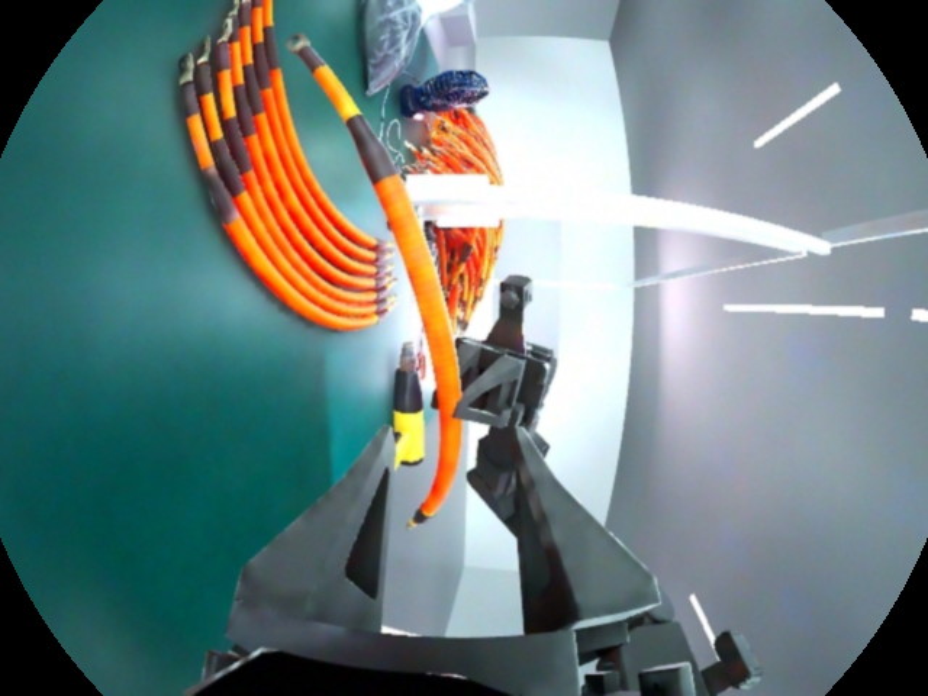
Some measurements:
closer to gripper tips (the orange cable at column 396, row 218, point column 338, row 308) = the orange cable at column 396, row 218
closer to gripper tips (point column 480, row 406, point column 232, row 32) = point column 480, row 406
